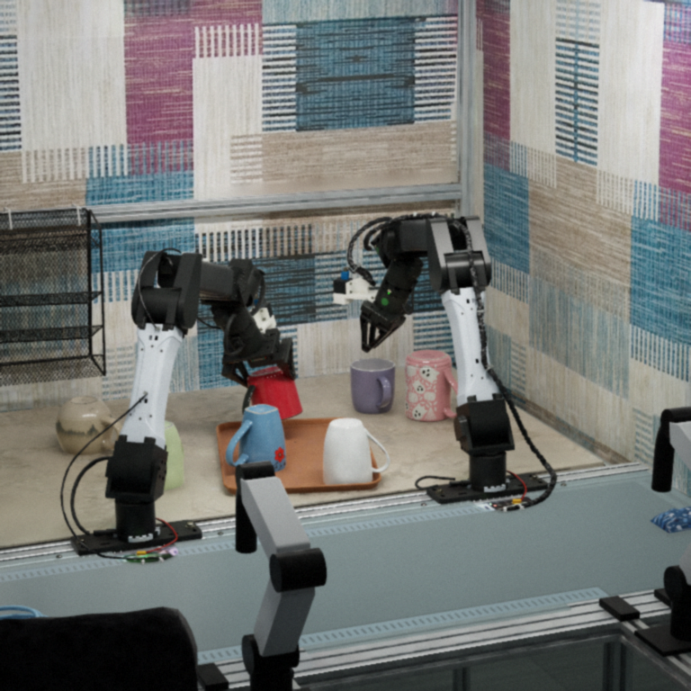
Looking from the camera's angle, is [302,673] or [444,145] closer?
[302,673]

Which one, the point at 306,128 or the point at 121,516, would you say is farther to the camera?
the point at 306,128

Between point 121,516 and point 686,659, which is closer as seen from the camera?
point 686,659

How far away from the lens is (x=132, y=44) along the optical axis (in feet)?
11.950

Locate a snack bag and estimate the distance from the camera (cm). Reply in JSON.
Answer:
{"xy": [672, 517], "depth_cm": 305.2}

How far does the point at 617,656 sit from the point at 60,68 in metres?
1.483

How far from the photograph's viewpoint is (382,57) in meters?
3.826

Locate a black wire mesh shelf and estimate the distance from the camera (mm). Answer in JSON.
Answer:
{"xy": [89, 277], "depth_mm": 3699}

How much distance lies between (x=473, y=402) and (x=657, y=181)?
1.576 ft

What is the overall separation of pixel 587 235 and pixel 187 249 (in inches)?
32.17

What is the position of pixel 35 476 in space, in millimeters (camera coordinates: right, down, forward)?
(-535, 226, 3335)

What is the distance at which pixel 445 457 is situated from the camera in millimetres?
3413

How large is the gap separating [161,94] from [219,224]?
287 mm

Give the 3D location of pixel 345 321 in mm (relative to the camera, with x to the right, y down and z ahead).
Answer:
(-1, -49, 3955)

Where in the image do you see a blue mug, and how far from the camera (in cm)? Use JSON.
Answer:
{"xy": [261, 441], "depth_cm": 331.2}

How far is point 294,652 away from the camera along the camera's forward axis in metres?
2.411

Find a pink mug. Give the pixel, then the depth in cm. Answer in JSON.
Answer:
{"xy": [428, 368], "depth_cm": 358.4}

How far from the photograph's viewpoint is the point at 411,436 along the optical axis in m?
3.529

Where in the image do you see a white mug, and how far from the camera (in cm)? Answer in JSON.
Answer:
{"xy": [349, 435], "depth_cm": 323.1}

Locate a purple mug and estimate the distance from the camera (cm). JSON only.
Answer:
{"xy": [369, 398], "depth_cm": 364.6}

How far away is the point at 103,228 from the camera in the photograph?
3.728 meters

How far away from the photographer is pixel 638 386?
11.027 feet

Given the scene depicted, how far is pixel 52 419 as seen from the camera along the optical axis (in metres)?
3.651
